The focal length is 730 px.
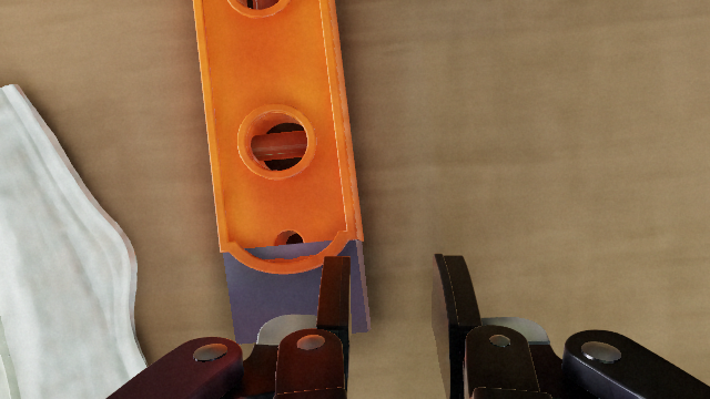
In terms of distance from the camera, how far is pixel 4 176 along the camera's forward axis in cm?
23.8

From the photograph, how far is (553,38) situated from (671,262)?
84mm

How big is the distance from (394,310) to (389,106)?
68 millimetres

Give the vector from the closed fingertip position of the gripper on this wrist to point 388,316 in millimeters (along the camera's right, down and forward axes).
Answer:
(2, 15, 56)

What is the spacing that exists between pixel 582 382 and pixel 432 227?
115 mm

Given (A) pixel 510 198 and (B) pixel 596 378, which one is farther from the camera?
(A) pixel 510 198

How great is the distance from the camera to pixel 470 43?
247mm

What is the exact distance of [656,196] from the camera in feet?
0.799

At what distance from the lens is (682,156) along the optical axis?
0.244 m

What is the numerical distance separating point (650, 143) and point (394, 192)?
87 millimetres

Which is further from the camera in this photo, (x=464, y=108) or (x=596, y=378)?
(x=464, y=108)

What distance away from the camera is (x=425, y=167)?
0.803 ft

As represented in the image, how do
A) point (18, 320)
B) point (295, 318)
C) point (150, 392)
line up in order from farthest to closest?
point (18, 320), point (295, 318), point (150, 392)

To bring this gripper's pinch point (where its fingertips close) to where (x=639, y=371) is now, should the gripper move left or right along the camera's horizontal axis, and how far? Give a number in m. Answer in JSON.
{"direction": "right", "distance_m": 0.040}

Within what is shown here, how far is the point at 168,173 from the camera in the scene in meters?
0.245

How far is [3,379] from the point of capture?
9.29 inches

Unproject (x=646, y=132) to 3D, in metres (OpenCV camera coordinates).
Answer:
(0.097, -0.022, 0.245)

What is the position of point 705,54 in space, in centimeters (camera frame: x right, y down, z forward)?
(11.8, -4.9, 24.6)

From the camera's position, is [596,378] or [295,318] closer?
[596,378]

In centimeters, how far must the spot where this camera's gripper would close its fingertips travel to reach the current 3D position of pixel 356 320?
4.6

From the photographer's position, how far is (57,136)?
9.71 inches

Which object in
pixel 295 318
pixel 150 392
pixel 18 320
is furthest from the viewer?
pixel 18 320

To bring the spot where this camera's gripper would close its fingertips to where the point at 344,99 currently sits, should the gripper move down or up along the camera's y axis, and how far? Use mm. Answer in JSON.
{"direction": "up", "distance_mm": 56}

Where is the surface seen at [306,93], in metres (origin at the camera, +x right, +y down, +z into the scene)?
(-0.015, -0.033, 0.230)

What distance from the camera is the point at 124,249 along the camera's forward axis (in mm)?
240

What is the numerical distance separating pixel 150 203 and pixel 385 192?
7.9 cm

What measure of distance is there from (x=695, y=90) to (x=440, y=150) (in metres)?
0.088
